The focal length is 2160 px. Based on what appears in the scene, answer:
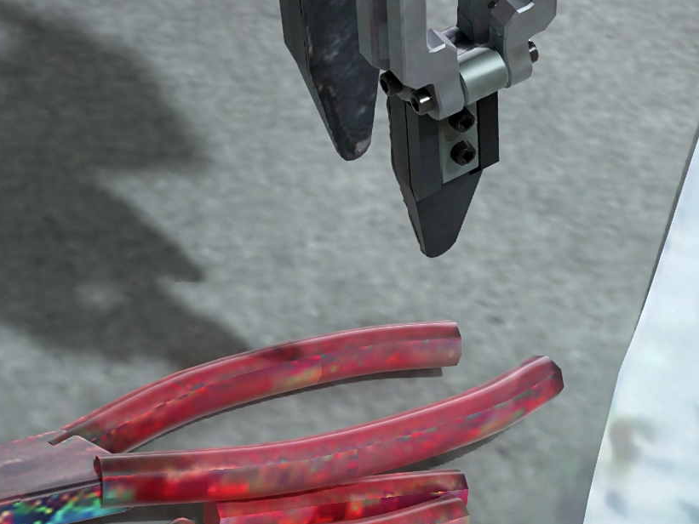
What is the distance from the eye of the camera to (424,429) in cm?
53.8

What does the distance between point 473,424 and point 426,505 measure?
0.082ft

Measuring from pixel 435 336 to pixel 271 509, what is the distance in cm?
8.4

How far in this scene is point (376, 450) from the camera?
1.739ft

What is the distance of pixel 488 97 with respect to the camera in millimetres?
461

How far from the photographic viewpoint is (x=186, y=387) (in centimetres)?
54.7

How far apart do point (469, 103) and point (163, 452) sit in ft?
0.421

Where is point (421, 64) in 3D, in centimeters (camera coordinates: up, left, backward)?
(3.9, -1.4, -42.6)

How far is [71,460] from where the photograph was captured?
512 mm

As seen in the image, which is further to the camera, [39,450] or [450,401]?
[450,401]

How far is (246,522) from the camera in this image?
0.521 meters

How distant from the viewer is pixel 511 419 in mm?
556

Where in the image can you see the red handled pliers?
(60, 486)

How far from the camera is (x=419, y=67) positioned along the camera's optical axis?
427mm

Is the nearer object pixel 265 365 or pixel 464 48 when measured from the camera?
pixel 464 48

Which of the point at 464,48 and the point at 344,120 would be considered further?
the point at 344,120

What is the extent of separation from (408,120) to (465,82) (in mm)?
25

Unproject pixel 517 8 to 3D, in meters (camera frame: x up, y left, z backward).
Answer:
(0.051, -0.034, -0.432)
